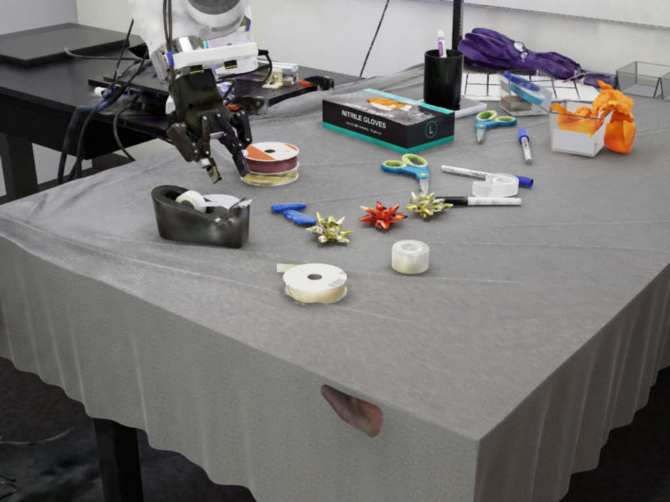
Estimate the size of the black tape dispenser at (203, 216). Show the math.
True span ≈ 14.0 cm
Edge pixels: (154, 210), (249, 222)
Span in pixels = √((249 − 154)² + (222 − 210)²) = 96 px
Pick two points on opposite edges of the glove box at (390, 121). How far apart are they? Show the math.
True span ≈ 27.4 cm
Edge pixels: (322, 103), (454, 139)
Span in pixels = √((454 − 322)² + (139 − 103)²) = 137 px
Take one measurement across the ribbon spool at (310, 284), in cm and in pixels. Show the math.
True span ≈ 7.6 cm
Edge pixels: (286, 284), (345, 284)
Span in pixels = 345 − 286 = 59 px
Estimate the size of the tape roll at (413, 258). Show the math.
True span ≈ 4.9 cm
Edge pixels: (392, 256), (428, 256)
Span in pixels = 428 − 392 = 36 px
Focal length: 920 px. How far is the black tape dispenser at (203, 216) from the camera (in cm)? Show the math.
Depth = focal length × true span ÷ span in pixels = 920 × 14.0 ÷ 96 = 134.2 cm
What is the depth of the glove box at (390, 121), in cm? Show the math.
Depth = focal length × true span ÷ span in pixels = 920 × 27.4 ÷ 137 = 184.0 cm
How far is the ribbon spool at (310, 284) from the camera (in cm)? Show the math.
Depth = focal length × true span ÷ span in pixels = 920 × 7.6 ÷ 59 = 118.5 cm
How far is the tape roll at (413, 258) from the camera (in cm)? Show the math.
Depth = focal length × true span ÷ span in pixels = 920 × 4.9 ÷ 36 = 125.2 cm
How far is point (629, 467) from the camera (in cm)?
201.1
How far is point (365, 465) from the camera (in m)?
1.03
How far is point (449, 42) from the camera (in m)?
2.54
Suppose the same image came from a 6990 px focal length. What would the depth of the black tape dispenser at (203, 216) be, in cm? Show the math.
Depth = focal length × true span ÷ span in pixels = 6990 × 14.0 ÷ 96 = 1019.4 cm
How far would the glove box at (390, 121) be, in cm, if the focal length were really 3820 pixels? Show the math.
Depth = focal length × true span ÷ span in pixels = 3820 × 27.4 ÷ 137 = 764.0 cm
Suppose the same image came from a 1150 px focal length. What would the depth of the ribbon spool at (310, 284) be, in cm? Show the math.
Depth = focal length × true span ÷ span in pixels = 1150 × 7.6 ÷ 59 = 148.1 cm
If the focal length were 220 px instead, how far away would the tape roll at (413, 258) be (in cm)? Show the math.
Depth = focal length × true span ÷ span in pixels = 220 × 4.9 ÷ 36 = 29.9 cm
